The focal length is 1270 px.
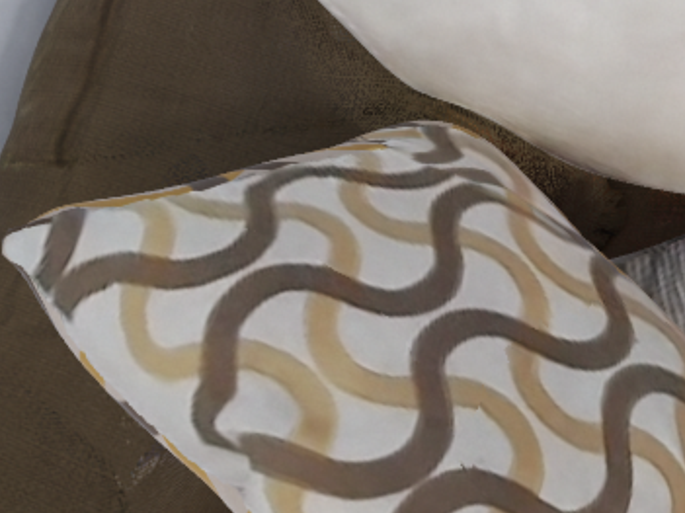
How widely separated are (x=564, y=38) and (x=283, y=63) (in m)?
0.307

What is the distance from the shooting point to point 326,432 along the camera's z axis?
2.132ft

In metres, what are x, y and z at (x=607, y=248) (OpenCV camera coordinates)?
(0.253, -0.008, 1.239)

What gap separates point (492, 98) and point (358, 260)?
28.8 cm

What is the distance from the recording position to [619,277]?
86.2cm

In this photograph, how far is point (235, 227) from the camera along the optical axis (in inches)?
29.27

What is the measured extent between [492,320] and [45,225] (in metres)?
0.267

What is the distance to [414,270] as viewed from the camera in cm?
74.9

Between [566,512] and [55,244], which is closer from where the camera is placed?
[566,512]

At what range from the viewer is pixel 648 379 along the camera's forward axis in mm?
764

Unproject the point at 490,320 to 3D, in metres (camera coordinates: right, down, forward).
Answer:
(0.084, 0.036, 0.734)

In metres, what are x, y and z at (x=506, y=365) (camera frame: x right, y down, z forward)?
(0.089, 0.060, 0.706)

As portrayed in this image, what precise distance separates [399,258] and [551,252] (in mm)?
128

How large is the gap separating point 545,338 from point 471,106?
31.7cm

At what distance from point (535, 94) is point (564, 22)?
3.78 inches

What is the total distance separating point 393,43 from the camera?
97.8 cm

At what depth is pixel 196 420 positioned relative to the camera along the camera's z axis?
27.05 inches

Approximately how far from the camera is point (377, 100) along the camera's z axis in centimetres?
110.6

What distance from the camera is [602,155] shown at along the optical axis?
99.4 cm
